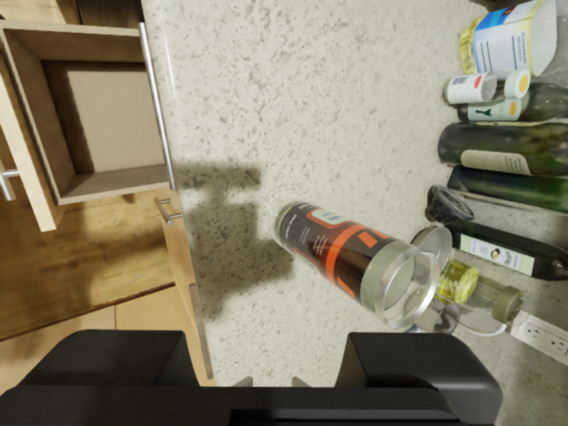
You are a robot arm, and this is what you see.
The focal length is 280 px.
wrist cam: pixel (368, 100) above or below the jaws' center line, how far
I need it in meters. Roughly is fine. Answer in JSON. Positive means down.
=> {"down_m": -0.15}
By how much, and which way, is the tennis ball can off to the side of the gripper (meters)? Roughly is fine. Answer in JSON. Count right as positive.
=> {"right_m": 0.08}
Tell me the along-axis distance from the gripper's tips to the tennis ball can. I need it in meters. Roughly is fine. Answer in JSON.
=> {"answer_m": 0.12}
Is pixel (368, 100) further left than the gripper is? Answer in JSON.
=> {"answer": false}
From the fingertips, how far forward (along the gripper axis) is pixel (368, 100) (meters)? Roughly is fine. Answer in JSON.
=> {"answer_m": 0.36}
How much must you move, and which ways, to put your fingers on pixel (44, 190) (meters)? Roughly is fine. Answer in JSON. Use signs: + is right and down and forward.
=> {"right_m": -0.33, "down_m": -0.03, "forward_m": 0.29}
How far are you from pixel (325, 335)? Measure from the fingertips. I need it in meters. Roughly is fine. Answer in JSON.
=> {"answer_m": 0.43}
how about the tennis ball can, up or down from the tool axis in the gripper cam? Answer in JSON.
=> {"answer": "up"}
